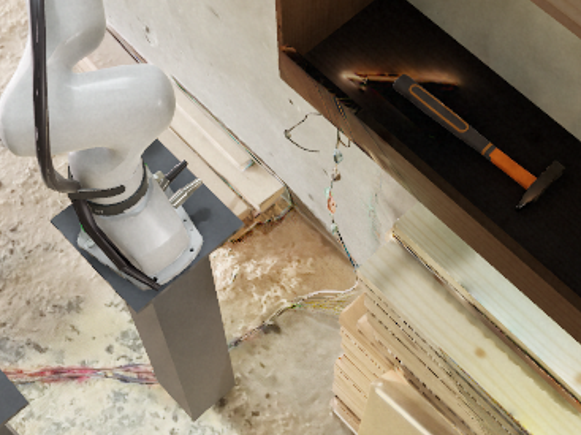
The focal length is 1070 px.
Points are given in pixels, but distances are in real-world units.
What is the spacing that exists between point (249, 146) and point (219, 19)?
480 millimetres

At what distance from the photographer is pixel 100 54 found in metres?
3.025

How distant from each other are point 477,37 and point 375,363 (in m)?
0.792

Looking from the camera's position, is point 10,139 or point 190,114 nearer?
point 10,139

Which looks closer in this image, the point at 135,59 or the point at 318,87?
the point at 318,87

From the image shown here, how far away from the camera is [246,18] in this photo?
227.4cm

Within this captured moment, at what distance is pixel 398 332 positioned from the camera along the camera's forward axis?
1.944 m

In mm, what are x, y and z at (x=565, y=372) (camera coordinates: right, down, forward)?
(452, 254, 1741)

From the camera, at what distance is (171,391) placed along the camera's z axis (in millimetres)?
2572

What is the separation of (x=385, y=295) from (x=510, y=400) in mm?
280

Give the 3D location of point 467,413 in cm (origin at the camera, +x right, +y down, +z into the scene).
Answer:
(32.0, 35.5, 192.6)

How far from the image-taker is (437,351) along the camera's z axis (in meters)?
1.854

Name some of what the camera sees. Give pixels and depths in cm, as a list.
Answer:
- wooden plank (526, 405): 178.1 cm
- wooden batten (236, 152): 279.0 cm

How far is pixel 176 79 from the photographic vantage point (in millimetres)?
2916

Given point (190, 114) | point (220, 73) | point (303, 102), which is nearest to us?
point (303, 102)

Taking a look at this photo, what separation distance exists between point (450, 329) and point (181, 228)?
495 mm

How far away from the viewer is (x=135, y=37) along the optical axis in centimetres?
294.8

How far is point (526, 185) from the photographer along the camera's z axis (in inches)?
60.06
